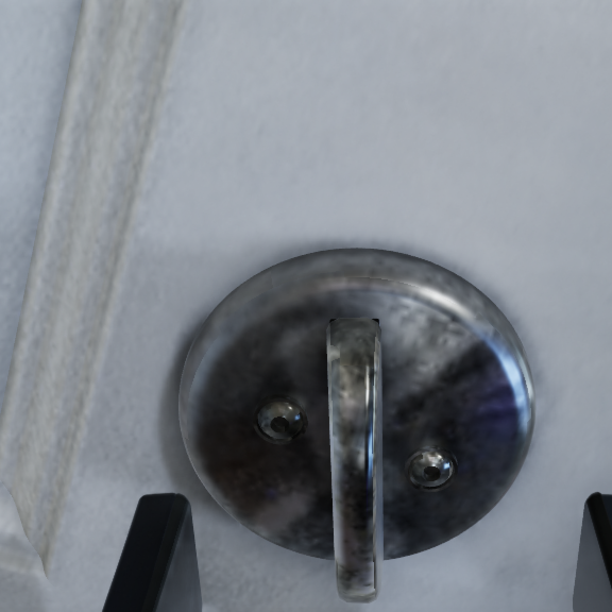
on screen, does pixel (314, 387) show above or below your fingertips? Above
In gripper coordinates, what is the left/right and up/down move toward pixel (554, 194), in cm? 2.7 cm right and 3.9 cm up
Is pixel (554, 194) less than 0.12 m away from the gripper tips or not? Yes
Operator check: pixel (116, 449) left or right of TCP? Left
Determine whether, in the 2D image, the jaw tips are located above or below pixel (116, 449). Below
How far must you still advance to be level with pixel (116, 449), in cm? 3.2 cm
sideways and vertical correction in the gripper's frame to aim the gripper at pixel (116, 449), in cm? 4.9 cm left and 1.1 cm down
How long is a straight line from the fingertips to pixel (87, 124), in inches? 3.1 in
